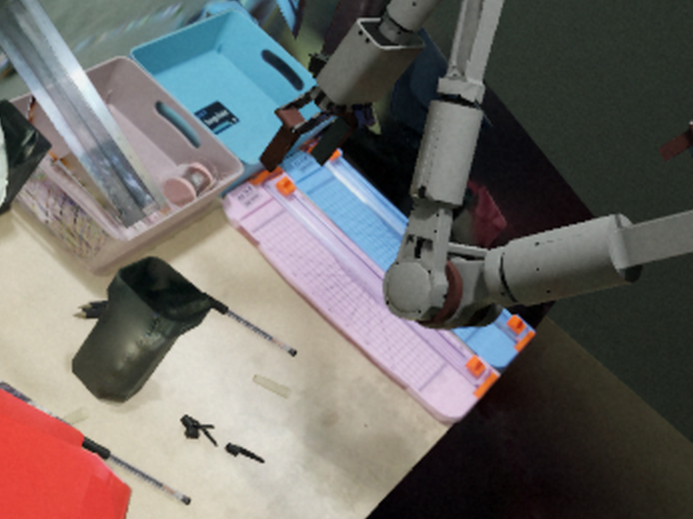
In reality, the black holder seen at (155, 309) is 0.09 m wide.
At full length, the black holder seen at (155, 309) measures close to 0.16 m.
The estimated depth of the black holder seen at (155, 309) from the camera is 1.74 m.
